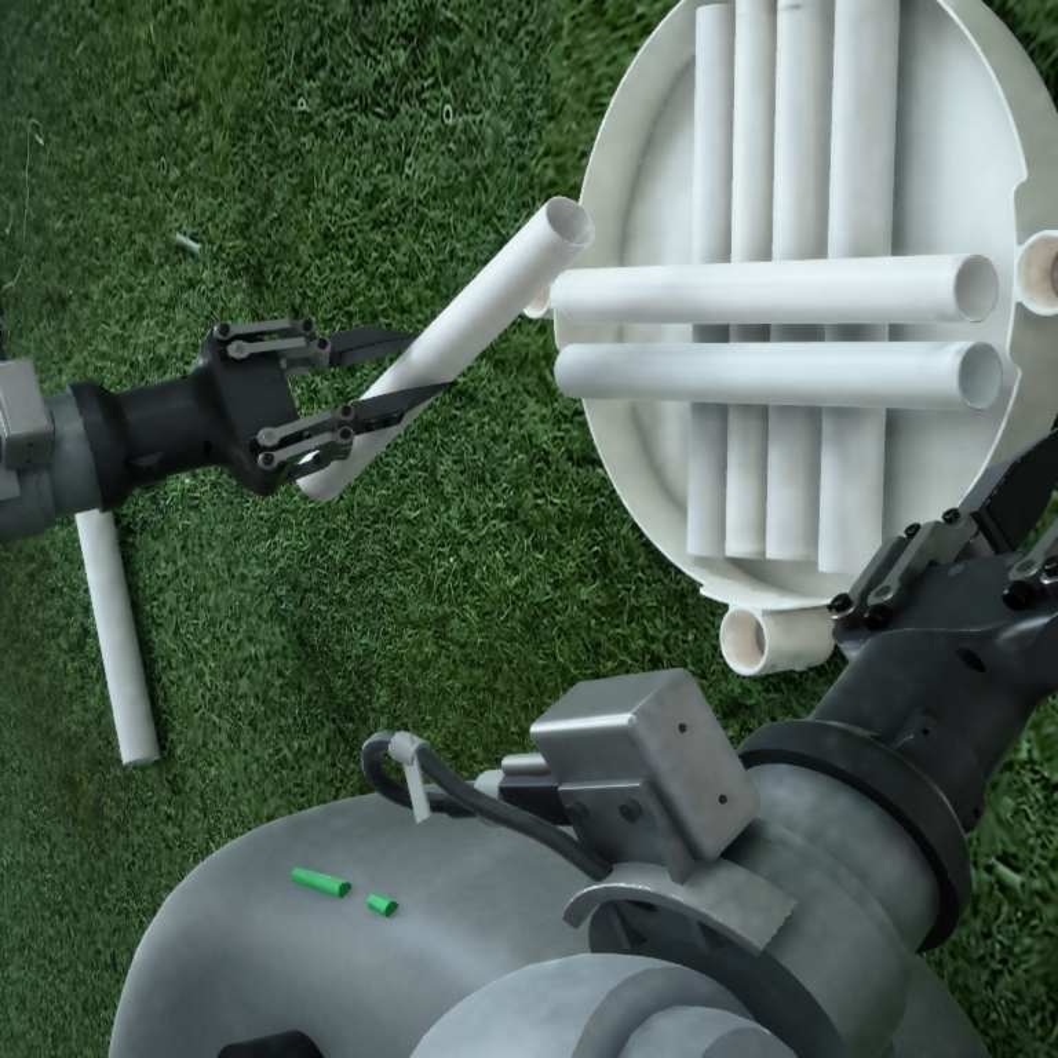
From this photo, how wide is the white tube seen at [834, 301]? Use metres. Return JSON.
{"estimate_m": 0.029}

